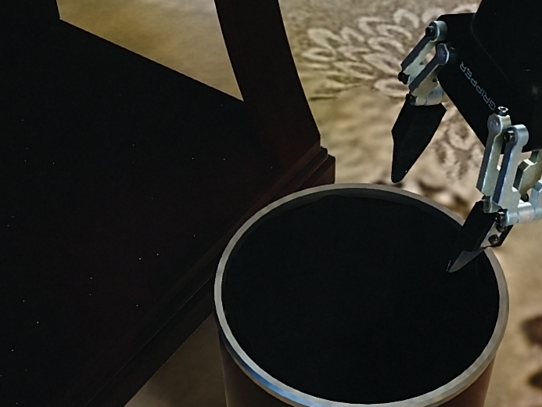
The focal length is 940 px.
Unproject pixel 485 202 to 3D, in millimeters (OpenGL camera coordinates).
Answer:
(106, 1, -469)

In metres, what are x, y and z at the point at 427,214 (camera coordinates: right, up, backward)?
(0.129, -0.009, -0.777)

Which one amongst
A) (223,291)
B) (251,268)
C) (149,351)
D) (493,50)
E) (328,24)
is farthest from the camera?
(328,24)

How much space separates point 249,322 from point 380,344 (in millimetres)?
174

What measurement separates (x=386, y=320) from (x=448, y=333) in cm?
8.9

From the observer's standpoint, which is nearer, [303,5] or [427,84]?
[427,84]

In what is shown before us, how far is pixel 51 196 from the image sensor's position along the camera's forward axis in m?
1.02

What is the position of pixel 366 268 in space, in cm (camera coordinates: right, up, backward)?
(8.8, -6.0, -86.6)

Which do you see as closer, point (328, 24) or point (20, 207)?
point (20, 207)

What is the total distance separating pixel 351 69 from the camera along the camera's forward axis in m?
1.30

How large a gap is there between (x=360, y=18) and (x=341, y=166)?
0.32 meters

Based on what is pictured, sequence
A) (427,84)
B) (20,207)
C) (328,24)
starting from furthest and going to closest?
(328,24) > (20,207) > (427,84)

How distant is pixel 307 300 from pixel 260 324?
55 mm

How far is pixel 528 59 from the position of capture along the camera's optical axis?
0.43 m

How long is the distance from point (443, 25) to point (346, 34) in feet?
2.92

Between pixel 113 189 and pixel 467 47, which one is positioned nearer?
pixel 467 47

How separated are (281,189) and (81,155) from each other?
0.23 meters

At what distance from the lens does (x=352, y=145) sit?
118.8 centimetres

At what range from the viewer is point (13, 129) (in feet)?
3.60

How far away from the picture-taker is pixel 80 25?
1388 mm

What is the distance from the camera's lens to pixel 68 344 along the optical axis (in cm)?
88.0

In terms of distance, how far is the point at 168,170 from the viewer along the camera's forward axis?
1042mm

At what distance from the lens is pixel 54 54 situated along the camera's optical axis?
1.20 meters
